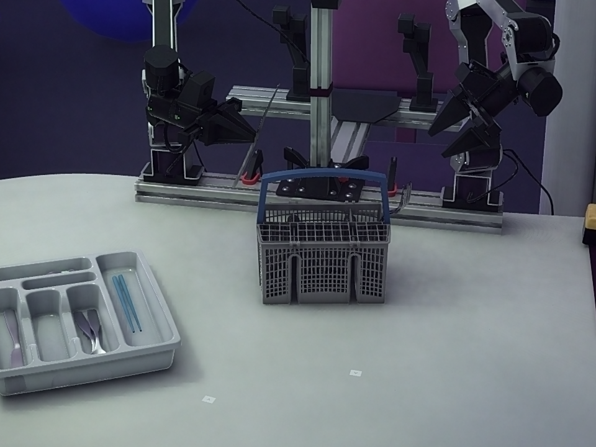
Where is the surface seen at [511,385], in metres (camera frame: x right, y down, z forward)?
(0.328, 0.248, 1.905)

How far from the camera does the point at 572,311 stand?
2097 millimetres

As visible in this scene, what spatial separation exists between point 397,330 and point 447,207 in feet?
1.273

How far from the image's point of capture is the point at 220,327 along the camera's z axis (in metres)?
2.049

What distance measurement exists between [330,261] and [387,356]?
0.247m

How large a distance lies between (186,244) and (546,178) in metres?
1.385

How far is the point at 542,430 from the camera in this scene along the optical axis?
1804mm

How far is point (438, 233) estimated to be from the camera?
2.343m

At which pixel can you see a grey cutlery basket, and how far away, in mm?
(365, 241), 2061 mm

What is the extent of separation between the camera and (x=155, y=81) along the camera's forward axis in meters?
2.095

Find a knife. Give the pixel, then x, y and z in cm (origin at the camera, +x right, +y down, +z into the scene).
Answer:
[11,327], at (-46.3, 16.8, 203.1)

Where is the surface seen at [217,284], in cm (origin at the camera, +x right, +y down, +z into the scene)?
(-14.0, 10.5, 217.4)

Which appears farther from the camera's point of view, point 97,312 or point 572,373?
point 97,312

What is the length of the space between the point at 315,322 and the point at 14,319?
49.2cm

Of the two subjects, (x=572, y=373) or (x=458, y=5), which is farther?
(x=458, y=5)

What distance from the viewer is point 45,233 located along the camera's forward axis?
233.6 centimetres

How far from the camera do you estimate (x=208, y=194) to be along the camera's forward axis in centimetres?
241.5

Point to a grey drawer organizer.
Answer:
(46,343)

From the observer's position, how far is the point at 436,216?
234.6cm

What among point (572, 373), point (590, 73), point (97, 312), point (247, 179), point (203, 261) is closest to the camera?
point (572, 373)
